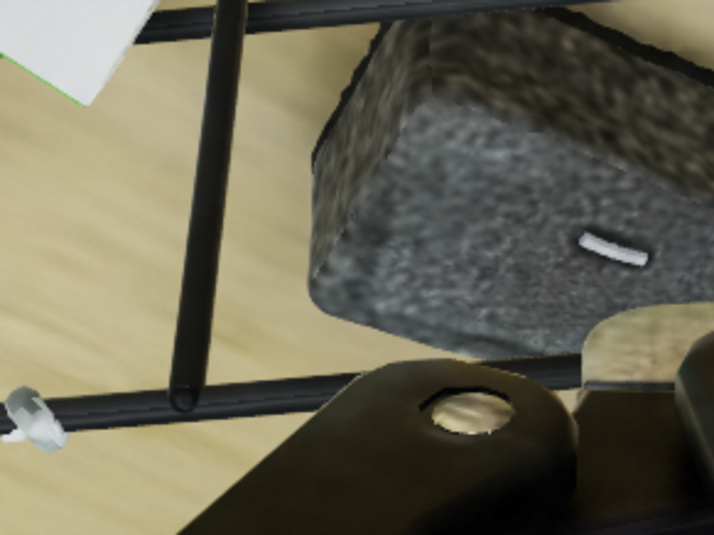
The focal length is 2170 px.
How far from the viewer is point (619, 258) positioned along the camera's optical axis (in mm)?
322

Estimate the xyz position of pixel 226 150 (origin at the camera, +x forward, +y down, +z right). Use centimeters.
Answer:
(25.3, -1.3, -1.5)

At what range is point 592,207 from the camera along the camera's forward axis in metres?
0.317

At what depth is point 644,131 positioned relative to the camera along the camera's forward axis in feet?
1.048

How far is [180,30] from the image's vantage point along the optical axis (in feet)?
0.894

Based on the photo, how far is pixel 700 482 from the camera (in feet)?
0.410

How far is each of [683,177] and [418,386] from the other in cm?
19.7

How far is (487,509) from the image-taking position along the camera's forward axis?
115mm

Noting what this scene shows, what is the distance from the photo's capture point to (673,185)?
314mm

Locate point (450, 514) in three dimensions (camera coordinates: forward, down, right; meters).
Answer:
(0.114, 0.013, 0.005)

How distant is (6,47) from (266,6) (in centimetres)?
3.2

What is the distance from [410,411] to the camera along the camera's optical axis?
0.123 meters

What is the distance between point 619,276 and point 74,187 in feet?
0.306

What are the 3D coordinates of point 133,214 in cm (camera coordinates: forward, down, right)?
(36.4, -0.9, -3.7)

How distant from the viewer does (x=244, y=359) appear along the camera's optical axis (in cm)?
38.8

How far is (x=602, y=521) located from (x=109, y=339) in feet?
0.887
